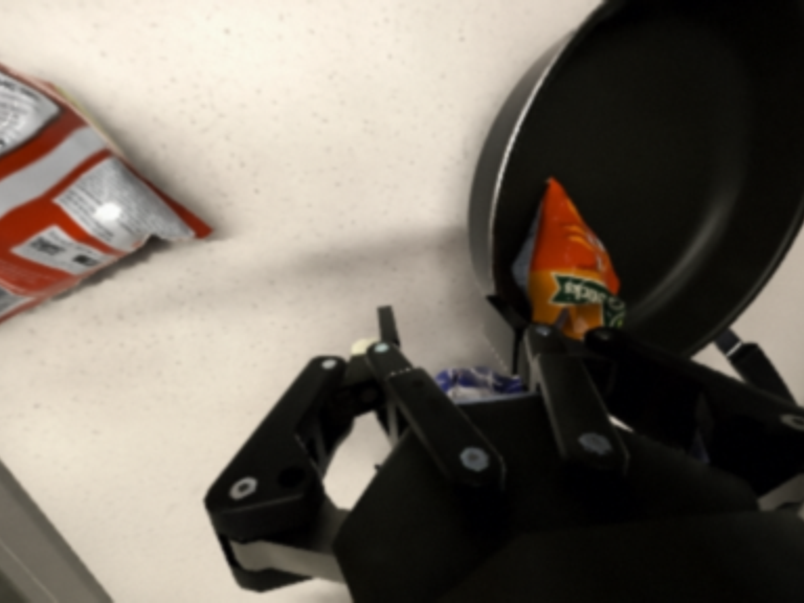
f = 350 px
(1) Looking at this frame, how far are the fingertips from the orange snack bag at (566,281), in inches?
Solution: 4.3 in
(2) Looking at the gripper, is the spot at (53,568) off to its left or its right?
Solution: left
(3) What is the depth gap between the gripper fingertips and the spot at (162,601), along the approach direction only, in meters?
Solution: 0.050 m
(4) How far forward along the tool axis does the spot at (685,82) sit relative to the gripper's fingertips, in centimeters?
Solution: 14.3 cm
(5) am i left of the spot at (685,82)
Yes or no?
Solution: yes
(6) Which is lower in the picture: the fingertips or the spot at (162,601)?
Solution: the spot at (162,601)
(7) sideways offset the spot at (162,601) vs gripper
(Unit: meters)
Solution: left by 0.225 m
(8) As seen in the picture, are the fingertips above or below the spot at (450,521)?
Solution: above
